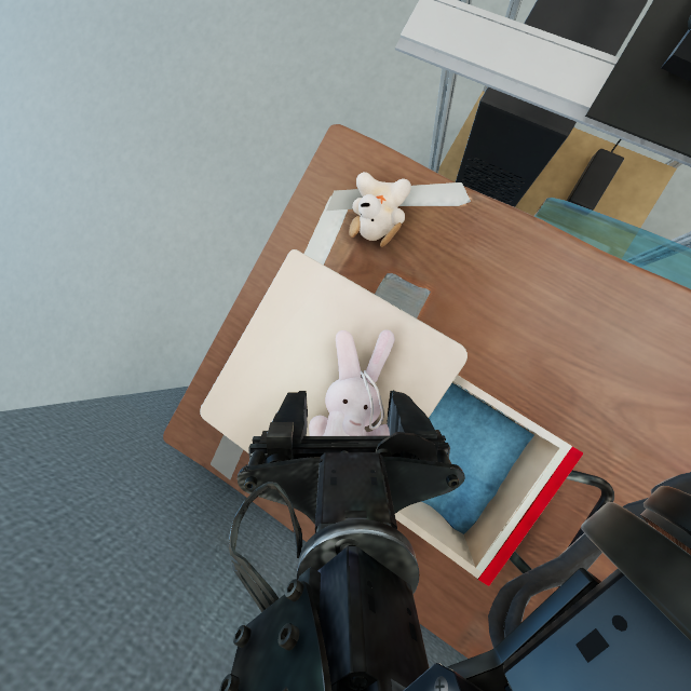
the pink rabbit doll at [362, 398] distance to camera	21 centimeters.
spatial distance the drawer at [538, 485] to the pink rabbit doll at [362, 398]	14 centimeters.
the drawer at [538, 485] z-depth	23 centimeters.
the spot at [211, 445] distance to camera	36 centimeters.
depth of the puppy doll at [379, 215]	31 centimeters.
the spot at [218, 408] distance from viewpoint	25 centimeters.
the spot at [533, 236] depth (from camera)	31 centimeters.
